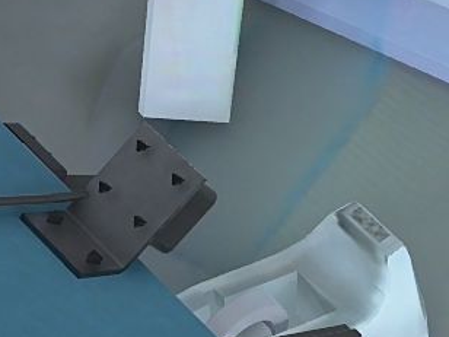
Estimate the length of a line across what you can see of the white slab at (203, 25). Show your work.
Physical span ≈ 3.8 cm
Opposite edges: (145, 21), (240, 29)
Span in the image = √((240 - 145)² + (29 - 21)²) = 95 px
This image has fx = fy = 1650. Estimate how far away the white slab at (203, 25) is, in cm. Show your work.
Depth = focal length · physical span / span in the image = 1650 · 3.8 / 95 = 66.0 cm
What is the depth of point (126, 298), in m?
0.456
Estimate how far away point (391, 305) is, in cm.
61.2
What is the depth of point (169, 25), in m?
0.655
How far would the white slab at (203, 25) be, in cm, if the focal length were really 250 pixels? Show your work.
Depth = focal length · physical span / span in the image = 250 · 3.8 / 95 = 10.0 cm
